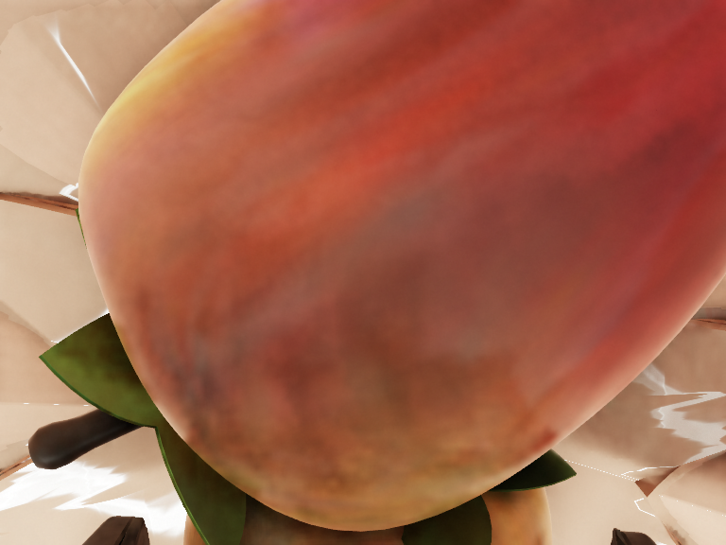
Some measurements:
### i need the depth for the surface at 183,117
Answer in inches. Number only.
2.0

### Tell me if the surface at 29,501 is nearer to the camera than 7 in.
yes

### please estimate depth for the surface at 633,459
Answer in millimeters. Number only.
116

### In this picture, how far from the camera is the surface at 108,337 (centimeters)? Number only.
6.8

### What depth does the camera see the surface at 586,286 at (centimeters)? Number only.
4.9

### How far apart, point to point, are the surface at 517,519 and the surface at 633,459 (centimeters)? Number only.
4.4

